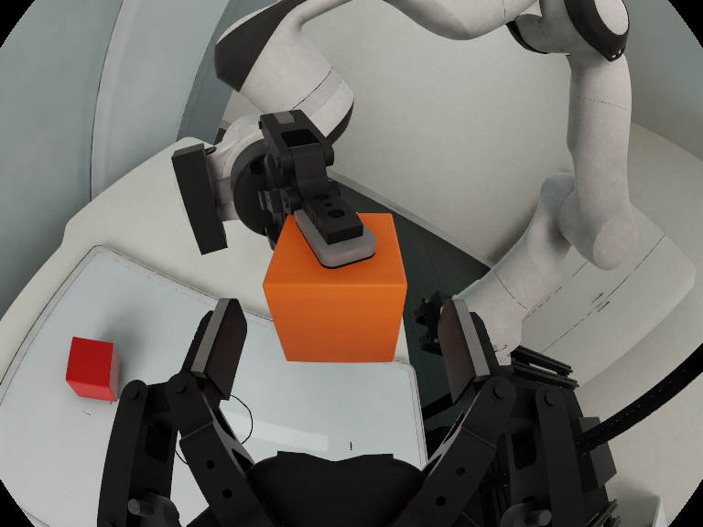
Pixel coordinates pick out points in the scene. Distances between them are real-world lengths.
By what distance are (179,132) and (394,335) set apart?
933 millimetres

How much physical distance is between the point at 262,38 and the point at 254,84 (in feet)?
0.163

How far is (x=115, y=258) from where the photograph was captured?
318 mm

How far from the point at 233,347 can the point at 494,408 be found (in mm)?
97

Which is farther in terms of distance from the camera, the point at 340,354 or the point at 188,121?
the point at 188,121

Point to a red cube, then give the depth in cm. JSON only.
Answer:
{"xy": [98, 369], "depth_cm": 18.4}

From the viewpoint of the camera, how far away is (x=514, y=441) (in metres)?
0.075

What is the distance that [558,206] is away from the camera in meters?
0.386

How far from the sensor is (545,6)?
0.629 ft

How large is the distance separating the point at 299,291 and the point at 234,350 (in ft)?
0.132

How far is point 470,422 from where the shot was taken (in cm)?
6.7

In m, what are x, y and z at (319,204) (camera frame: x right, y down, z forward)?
(-0.013, -0.023, 0.111)

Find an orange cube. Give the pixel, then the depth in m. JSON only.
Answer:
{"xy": [358, 332], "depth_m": 0.109}

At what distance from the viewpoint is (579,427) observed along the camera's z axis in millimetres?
508

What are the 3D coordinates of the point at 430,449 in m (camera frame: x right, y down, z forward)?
(0.236, 0.556, 0.699)

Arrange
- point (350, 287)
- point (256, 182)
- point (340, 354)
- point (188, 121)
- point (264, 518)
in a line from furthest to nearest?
1. point (188, 121)
2. point (256, 182)
3. point (340, 354)
4. point (350, 287)
5. point (264, 518)

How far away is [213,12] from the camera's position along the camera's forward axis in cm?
44.6

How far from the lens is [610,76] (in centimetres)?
21.2

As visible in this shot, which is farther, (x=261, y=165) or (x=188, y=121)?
(x=188, y=121)
